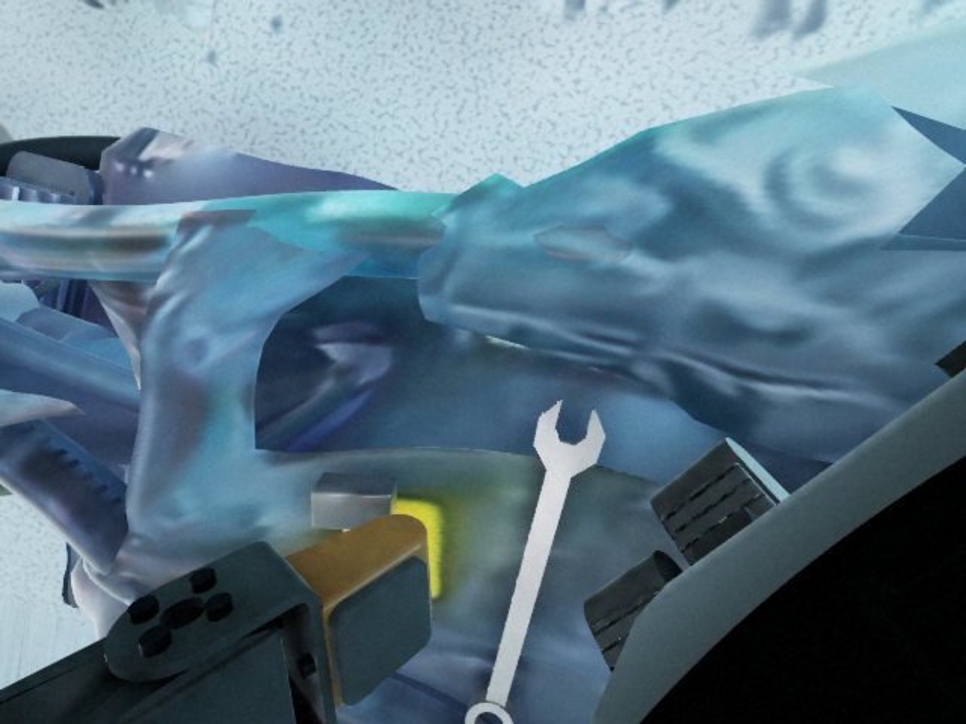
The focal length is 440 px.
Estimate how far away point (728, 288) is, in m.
0.11
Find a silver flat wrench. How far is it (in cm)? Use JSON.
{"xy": [568, 462], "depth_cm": 12.4}
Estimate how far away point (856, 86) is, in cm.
9.6
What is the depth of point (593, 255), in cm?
11.7
